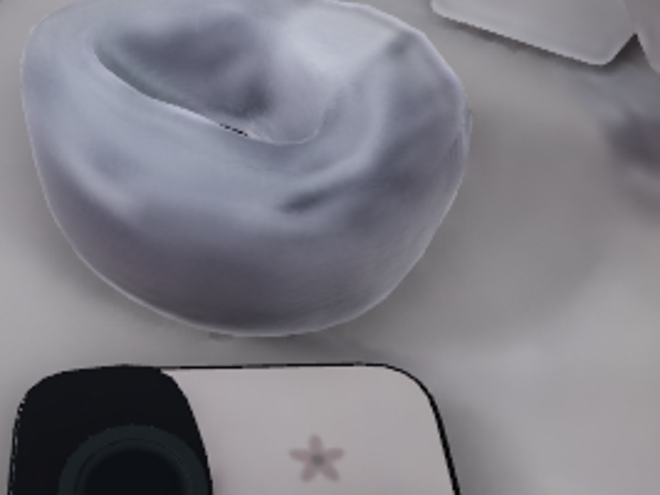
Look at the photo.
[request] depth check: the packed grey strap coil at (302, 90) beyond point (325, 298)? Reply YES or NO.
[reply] YES
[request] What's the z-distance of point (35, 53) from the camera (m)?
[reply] 0.174 m
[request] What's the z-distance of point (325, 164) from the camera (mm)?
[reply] 165 mm
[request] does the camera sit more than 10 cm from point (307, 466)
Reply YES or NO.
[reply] YES
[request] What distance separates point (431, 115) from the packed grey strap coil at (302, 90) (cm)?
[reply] 2.9 cm
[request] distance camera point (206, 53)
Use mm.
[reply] 201 mm
